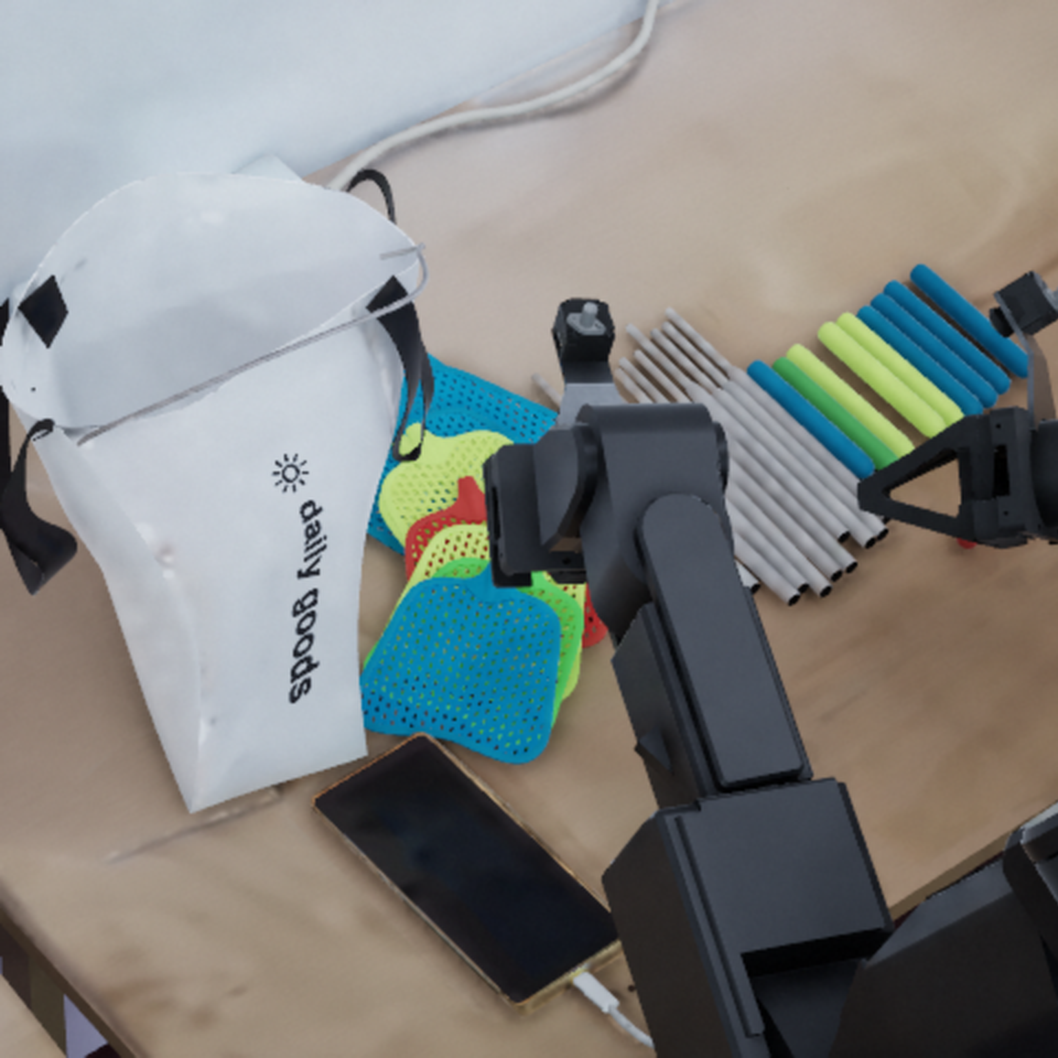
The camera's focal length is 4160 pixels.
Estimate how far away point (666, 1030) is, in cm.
189.8
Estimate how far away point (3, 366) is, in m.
2.005
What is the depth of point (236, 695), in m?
2.111
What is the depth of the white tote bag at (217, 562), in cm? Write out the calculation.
Real span ≈ 32.4 cm
Edge pixels: (217, 174), (217, 804)
Apparent span = 804 − 174 = 630 px
Depth = focal length × real span / apparent span = 4160 × 32.4 / 630 = 213.9 cm
